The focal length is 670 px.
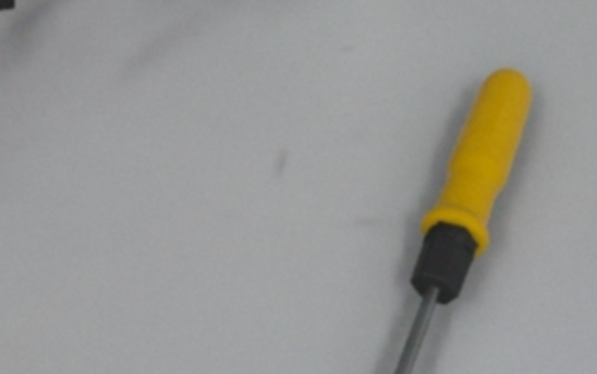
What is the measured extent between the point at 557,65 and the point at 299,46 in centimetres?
10.3

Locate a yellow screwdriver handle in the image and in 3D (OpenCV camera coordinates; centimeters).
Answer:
[502,109], at (6.5, -2.5, 21.5)

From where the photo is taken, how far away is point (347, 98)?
256 mm

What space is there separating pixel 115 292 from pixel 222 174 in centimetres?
5.5

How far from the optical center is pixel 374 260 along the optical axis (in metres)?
0.205

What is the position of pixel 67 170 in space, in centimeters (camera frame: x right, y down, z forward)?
(-8.6, -0.6, 25.0)

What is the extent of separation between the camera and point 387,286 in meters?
0.198

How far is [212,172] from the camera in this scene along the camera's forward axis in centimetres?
23.9

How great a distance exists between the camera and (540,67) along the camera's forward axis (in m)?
0.253

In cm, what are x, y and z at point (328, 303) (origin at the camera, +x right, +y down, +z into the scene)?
(0.9, 3.3, 19.7)

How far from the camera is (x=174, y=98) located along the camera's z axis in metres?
0.271

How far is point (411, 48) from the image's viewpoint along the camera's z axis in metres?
0.272

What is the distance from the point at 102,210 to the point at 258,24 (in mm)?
116

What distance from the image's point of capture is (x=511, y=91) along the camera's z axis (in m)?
0.221

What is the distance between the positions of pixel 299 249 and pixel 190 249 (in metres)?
0.035
